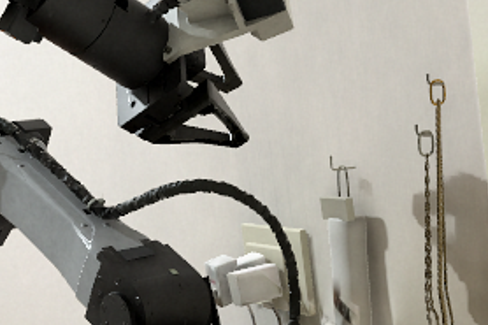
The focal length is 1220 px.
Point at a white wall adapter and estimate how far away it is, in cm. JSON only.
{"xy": [265, 276], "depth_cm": 108.6}
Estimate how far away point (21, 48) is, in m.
1.730
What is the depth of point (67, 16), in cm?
81.0
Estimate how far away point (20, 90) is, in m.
1.767
